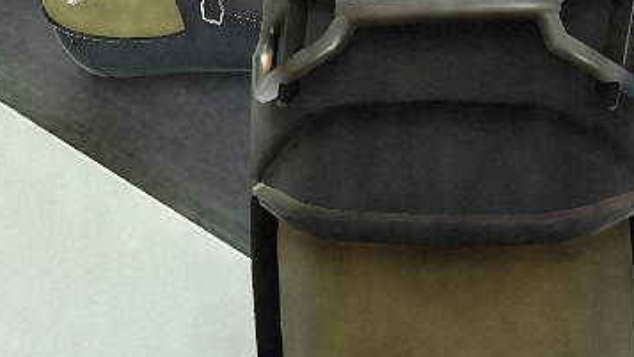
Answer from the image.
The surface at column 224, row 18 vs the surface at column 457, row 196: is the first one farther from the camera? Answer yes or no. -> yes
closer to camera: the surface at column 576, row 75 or the surface at column 171, row 20? -> the surface at column 576, row 75
Looking at this photo, what's the depth of the surface at column 61, row 325? No need to be exact. -> around 38 cm
Is the surface at column 213, row 283 at less than 90 cm from the camera? Answer yes or no. -> yes
What's the distance to the surface at column 173, row 245 from the camera position? No need to be exact. -> around 39 cm
How distant is the surface at column 457, row 196 from the surface at column 173, row 245? No need to be exact. -> around 36 cm
